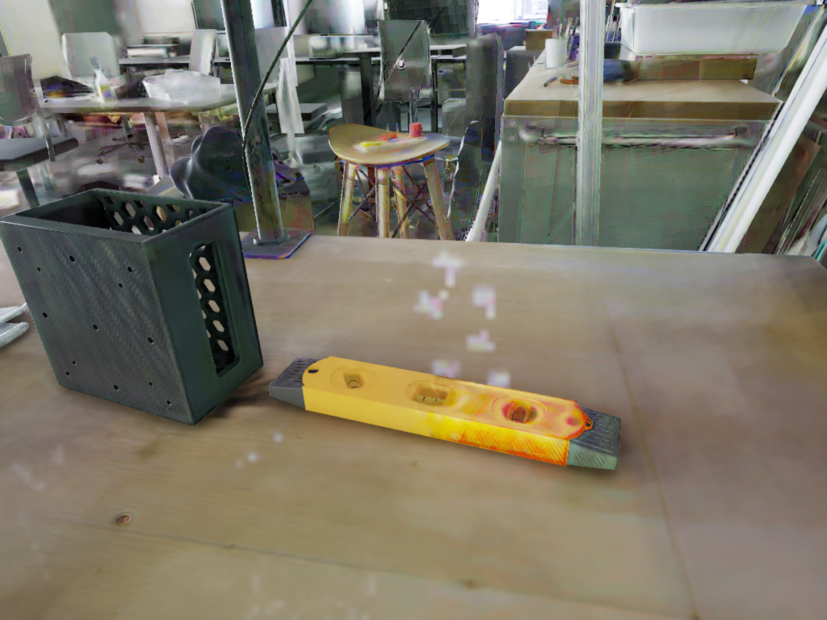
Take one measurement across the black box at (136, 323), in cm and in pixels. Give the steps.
Actual size ≈ 17.0 cm
Endpoints: (111, 189), (153, 414)
Apparent size = √((153 − 111)² + (414 − 189)²) = 229 px
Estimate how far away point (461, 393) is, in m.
0.376
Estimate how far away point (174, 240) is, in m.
0.340
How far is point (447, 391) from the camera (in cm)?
38.6
